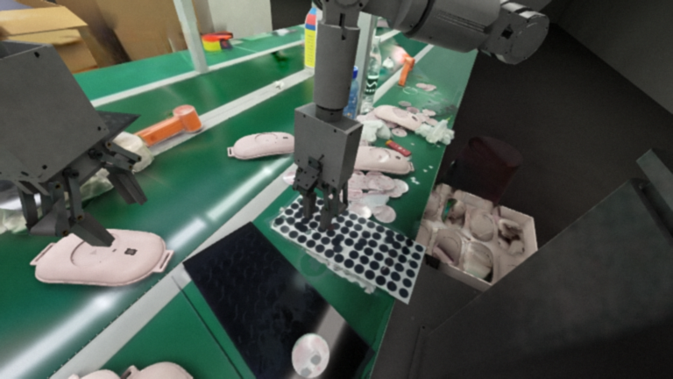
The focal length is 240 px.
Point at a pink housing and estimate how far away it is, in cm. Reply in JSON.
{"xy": [139, 260], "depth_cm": 37.2}
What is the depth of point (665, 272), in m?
0.171
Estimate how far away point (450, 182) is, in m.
1.500
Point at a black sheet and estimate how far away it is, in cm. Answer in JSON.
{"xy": [227, 271], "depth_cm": 38.8}
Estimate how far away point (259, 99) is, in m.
0.861
